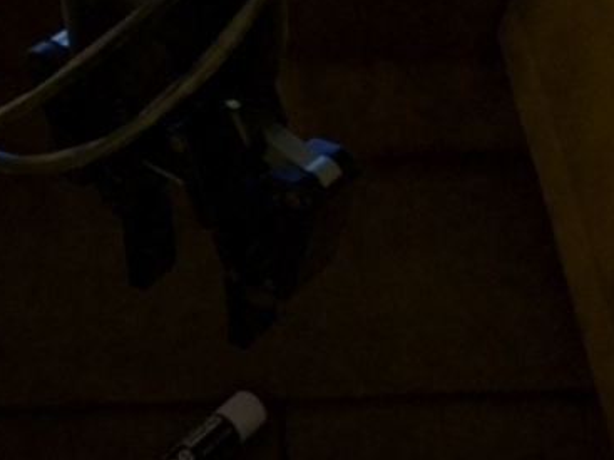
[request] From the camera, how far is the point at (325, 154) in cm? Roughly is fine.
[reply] The distance from the camera to the point at (325, 154) is 52 cm.
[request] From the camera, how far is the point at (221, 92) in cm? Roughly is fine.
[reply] The distance from the camera to the point at (221, 92) is 51 cm.
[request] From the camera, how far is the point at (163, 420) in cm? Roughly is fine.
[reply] The distance from the camera to the point at (163, 420) is 75 cm.
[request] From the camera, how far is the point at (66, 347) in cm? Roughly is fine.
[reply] The distance from the camera to the point at (66, 347) is 78 cm.
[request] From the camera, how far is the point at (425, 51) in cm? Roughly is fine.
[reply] The distance from the camera to the point at (425, 51) is 83 cm.
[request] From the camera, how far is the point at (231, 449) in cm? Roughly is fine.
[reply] The distance from the camera to the point at (231, 449) is 73 cm.
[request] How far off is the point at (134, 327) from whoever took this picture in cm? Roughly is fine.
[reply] From the look of it, the point at (134, 327) is 79 cm from the camera.
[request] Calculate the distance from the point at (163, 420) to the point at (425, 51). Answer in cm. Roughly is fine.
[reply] Measured in 3D, the distance from the point at (163, 420) to the point at (425, 51) is 24 cm.
